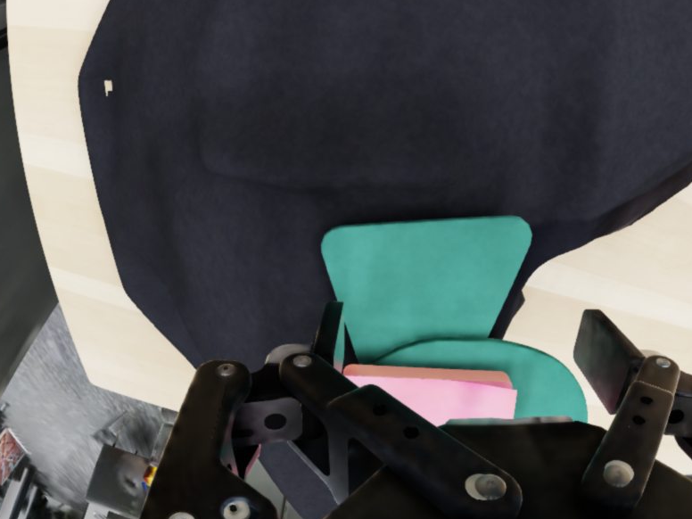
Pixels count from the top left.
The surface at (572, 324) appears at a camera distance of 32.5 centimeters.
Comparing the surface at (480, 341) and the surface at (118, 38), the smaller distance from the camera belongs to the surface at (480, 341).
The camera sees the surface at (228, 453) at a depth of 8.7 centimeters.
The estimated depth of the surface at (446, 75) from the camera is 15.2 centimeters.
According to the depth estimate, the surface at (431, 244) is 16.2 centimeters from the camera.
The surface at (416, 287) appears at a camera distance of 16.8 centimeters.
